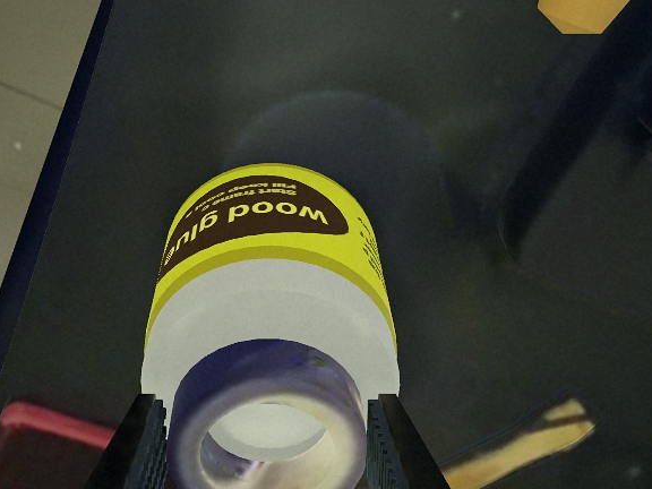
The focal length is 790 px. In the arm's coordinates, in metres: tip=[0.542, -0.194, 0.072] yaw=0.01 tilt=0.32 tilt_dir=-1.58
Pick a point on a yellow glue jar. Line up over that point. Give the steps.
Yellow glue jar: at (230, 224)
Going straight down, the gripper lands at: (267, 388)
Offset right in the image ≈ -0.012 m
Offset up in the image ≈ 0.035 m
Image right, in the arm's axes = (cos(yaw), sin(yaw)) = (cos(0.01), sin(0.01)) = (1.000, 0.010)
Image up, in the arm's axes = (-sin(yaw), cos(yaw)) = (-0.010, 1.000)
Move = offset right * image right + offset up * image up = -0.012 * (1.000, 0.010) + 0.035 * (-0.010, 1.000) = (-0.012, 0.035) m
New position = tip + move = (0.542, -0.194) + (-0.012, 0.035) = (0.530, -0.159) m
Distance to move = sqrt((-0.012)^2 + 0.035^2) = 0.037 m
Already lined up (within 0.02 m)? 0.037 >= 0.02, so no
